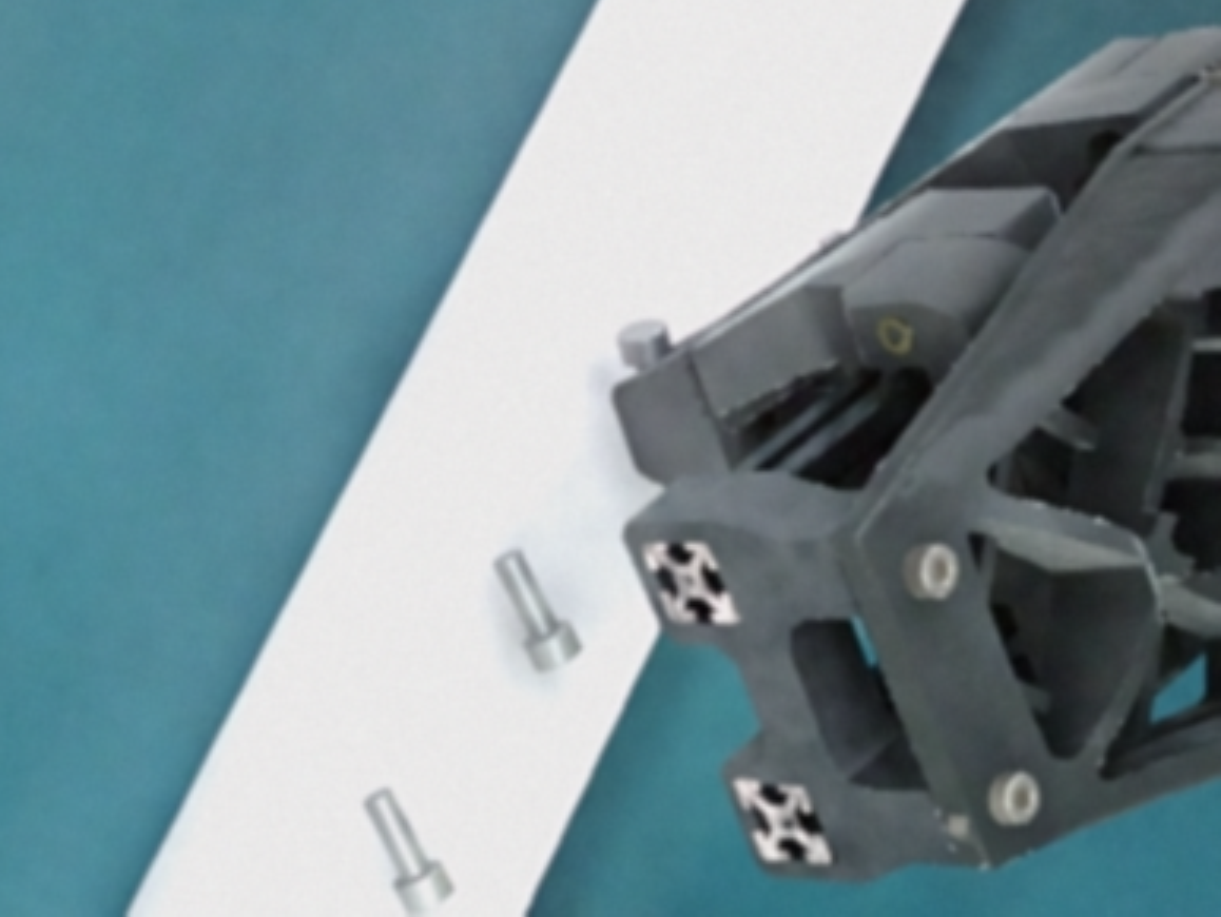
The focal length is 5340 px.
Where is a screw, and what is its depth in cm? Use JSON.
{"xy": [558, 640], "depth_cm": 66.6}
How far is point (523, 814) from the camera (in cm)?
67.0
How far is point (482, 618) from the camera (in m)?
0.667
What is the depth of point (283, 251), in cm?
66.6
